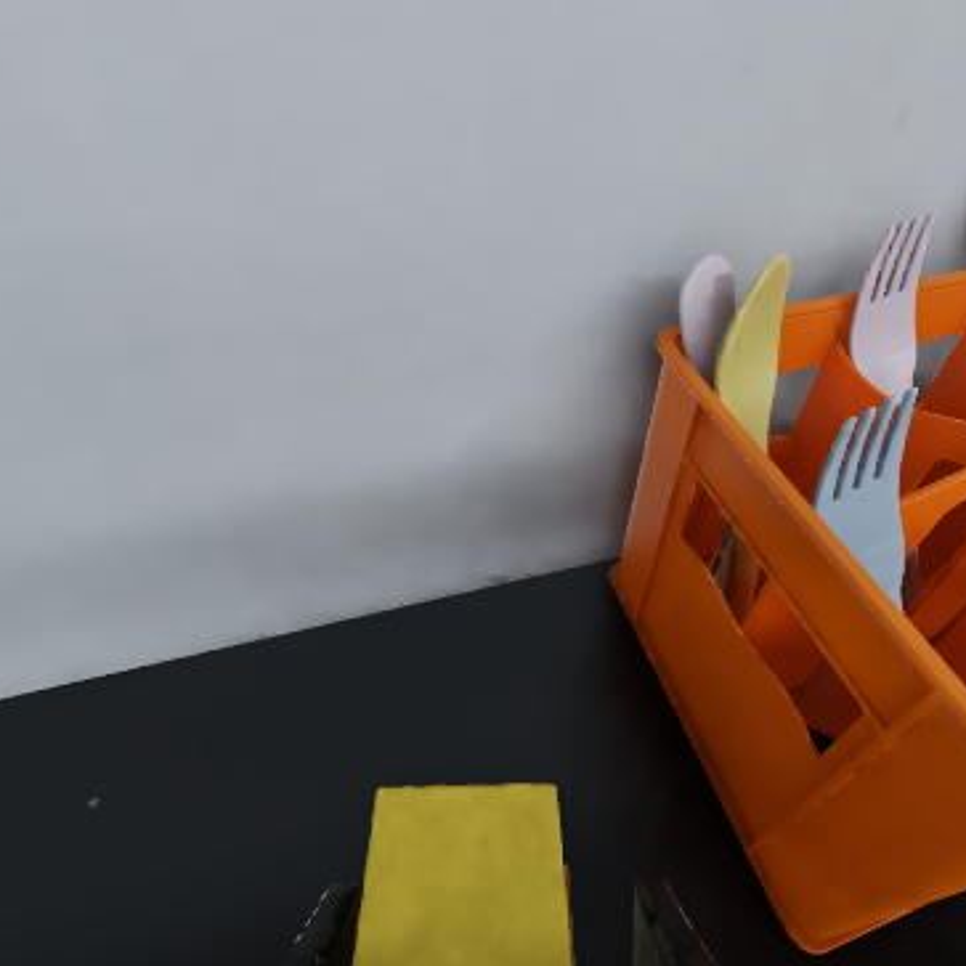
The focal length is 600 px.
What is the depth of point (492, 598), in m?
0.254
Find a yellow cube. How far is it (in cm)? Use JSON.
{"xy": [476, 882], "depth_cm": 10.2}
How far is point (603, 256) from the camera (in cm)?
16.9
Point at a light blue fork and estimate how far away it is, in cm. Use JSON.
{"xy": [850, 513], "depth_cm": 13.6}
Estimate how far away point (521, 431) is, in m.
0.208
